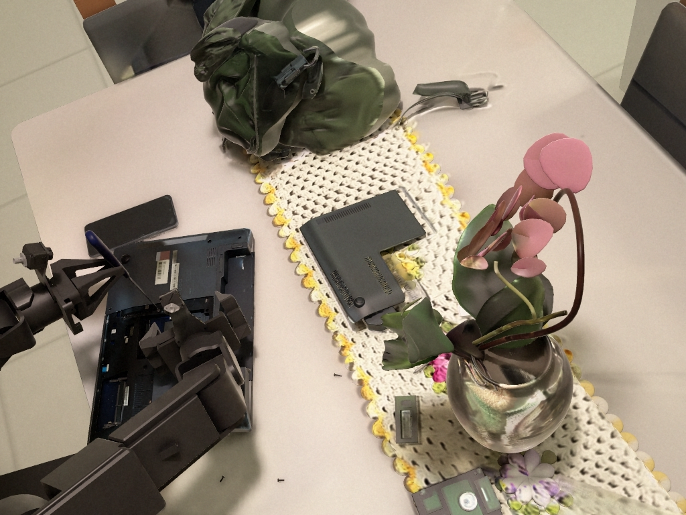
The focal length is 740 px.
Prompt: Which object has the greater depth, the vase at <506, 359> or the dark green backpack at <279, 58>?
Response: the dark green backpack

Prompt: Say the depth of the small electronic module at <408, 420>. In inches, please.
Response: 40.3 in

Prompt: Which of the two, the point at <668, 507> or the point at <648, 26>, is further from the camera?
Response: the point at <648, 26>

